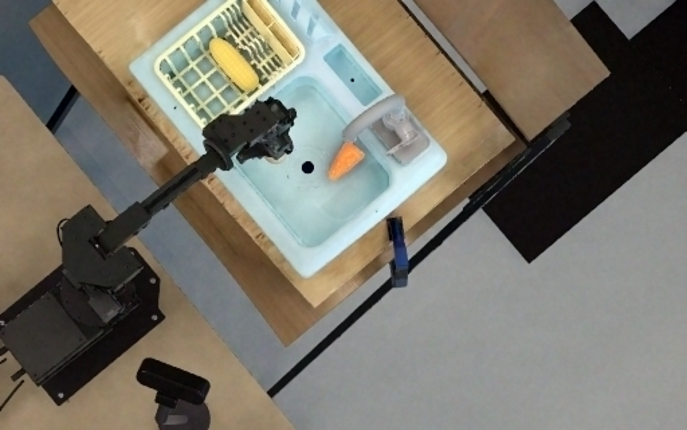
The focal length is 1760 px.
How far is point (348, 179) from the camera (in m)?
2.495
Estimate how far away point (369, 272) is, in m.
2.517
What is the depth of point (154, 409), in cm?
254.9
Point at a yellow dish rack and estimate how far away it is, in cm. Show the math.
Position in the image: (285, 36)
Endpoints: (178, 100), (281, 17)
Size in pixels = sqrt((281 - 178)^2 + (100 - 17)^2) = 132 px
Physical size: about 18.4 cm
Depth = focal length * physical size / size in pixels = 1760 * 18.4 / 132 = 245.3 cm
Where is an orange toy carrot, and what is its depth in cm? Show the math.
Position in the image: (350, 157)
Endpoints: (328, 176), (356, 148)
Size in pixels = sqrt((356 - 328)^2 + (176 - 148)^2) = 40 px
Physical size: about 5.7 cm
Depth = focal length * physical size / size in pixels = 1760 * 5.7 / 40 = 250.8 cm
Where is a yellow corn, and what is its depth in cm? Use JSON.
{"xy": [239, 74], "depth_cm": 246.5}
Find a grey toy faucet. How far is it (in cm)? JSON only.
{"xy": [395, 112], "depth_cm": 233.3}
